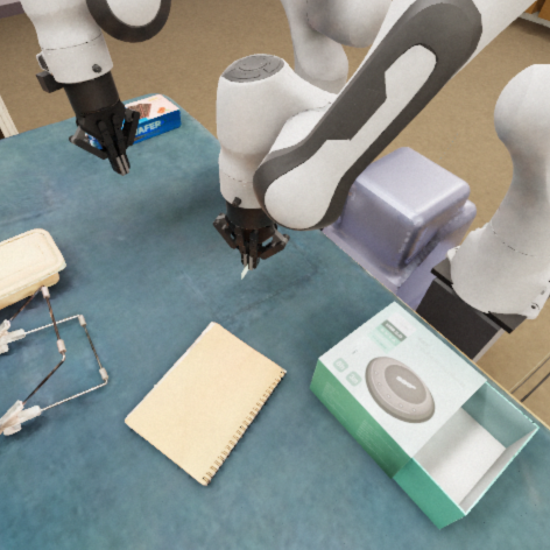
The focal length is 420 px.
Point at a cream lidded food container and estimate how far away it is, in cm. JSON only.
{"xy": [53, 276], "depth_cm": 74.9}
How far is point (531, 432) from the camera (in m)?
0.532
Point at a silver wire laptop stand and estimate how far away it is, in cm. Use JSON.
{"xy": [11, 416], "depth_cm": 57.1}
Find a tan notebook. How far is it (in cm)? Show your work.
Location: (197, 418)
Edges: (165, 454), (244, 342)
Size in the image = √((244 - 165)² + (454 - 342)²) = 137 px
Actual size ≈ 20.4 cm
Distance = focal length × actual size / size in the image = 420 × 20.4 / 137 = 62.5 cm
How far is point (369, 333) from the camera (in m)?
0.608
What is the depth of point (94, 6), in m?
0.498
